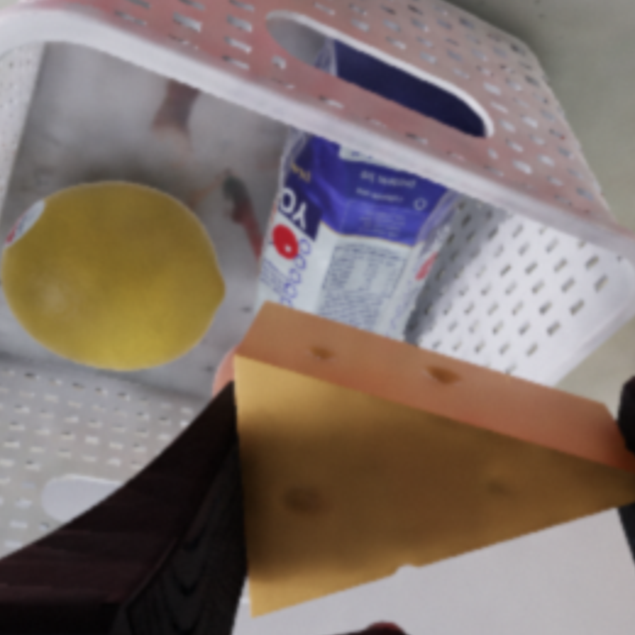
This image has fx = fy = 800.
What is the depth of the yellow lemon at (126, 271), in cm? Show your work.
True size ≈ 5.9 cm
Edges: (12, 310), (212, 243)
Size in the image = √((212 − 12)² + (310 − 243)²) = 211 px
Depth = focal length × true size ÷ size in the image = 800 × 5.9 ÷ 211 = 22.4 cm
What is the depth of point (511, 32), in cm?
23.0
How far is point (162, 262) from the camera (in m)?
0.22
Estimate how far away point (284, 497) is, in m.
0.13
